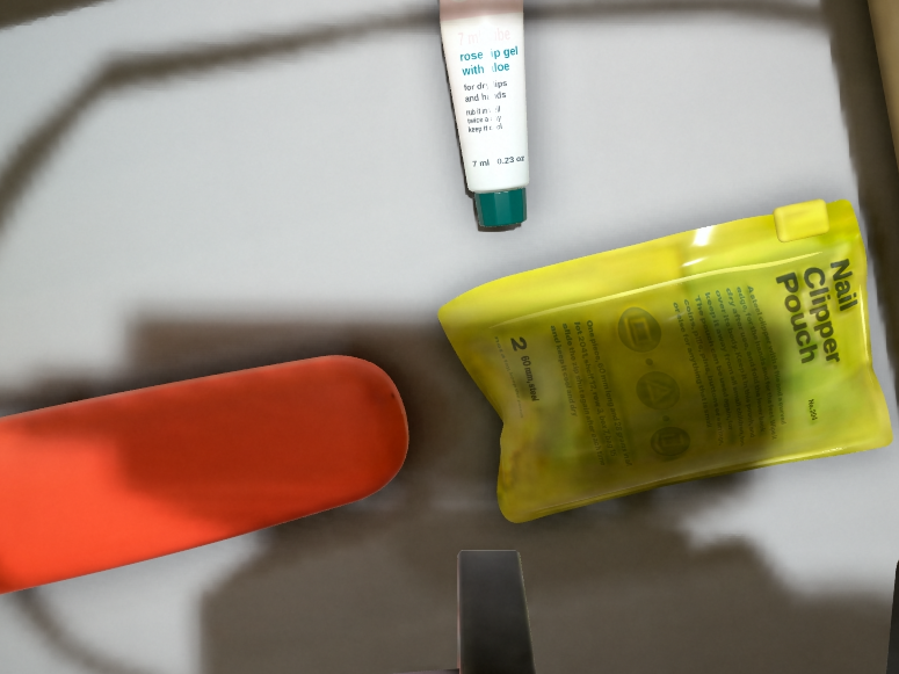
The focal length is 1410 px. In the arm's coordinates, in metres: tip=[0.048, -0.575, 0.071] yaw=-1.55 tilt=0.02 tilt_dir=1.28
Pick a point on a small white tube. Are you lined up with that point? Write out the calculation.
Small white tube: at (473, 26)
Where the gripper would land: (601, 321)
Offset right in the image: about -0.032 m
Offset up in the image: about 0.066 m
Image right, in the arm's axes = (cos(yaw), sin(yaw)) = (cos(-1.55), sin(-1.55)) = (0.021, -1.000)
Image up, in the arm's axes = (-sin(yaw), cos(yaw)) = (1.000, 0.021)
Move = offset right * image right + offset up * image up = -0.032 * (0.021, -1.000) + 0.066 * (1.000, 0.021) = (0.065, 0.033) m
Goal = tip + move = (0.048, -0.575) + (0.065, 0.033) = (0.113, -0.542) m
Distance to move = sqrt(0.065^2 + 0.033^2) = 0.073 m
Lined up (within 0.02 m)? 0.073 >= 0.02, so no
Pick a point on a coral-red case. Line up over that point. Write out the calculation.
Coral-red case: at (14, 497)
Where the gripper would land: (601, 321)
Offset right in the image: about -0.139 m
Offset up in the image: about -0.045 m
Image right, in the arm's axes = (cos(yaw), sin(yaw)) = (cos(-1.55), sin(-1.55)) = (0.021, -1.000)
Image up, in the arm's axes = (-sin(yaw), cos(yaw)) = (1.000, 0.021)
Move = offset right * image right + offset up * image up = -0.139 * (0.021, -1.000) + (-0.045) * (1.000, 0.021) = (-0.048, 0.138) m
Goal = tip + move = (0.048, -0.575) + (-0.048, 0.138) = (0.000, -0.437) m
Distance to move = sqrt((-0.048)^2 + 0.138^2) = 0.146 m
Lined up already (within 0.02 m)? 0.146 >= 0.02, so no
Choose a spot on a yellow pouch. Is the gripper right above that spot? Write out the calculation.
Yellow pouch: at (770, 303)
Where the gripper would land: (601, 321)
Offset right in the image: about 0.038 m
Offset up in the image: about 0.005 m
Image right, in the arm's axes = (cos(yaw), sin(yaw)) = (cos(-1.55), sin(-1.55)) = (0.021, -1.000)
Image up, in the arm's axes = (-sin(yaw), cos(yaw)) = (1.000, 0.021)
Move = offset right * image right + offset up * image up = 0.038 * (0.021, -1.000) + 0.005 * (1.000, 0.021) = (0.006, -0.038) m
Goal = tip + move = (0.048, -0.575) + (0.006, -0.038) = (0.054, -0.613) m
Distance to move = sqrt(0.006^2 + (-0.038)^2) = 0.038 m
Lined up (within 0.02 m)? 0.038 >= 0.02, so no
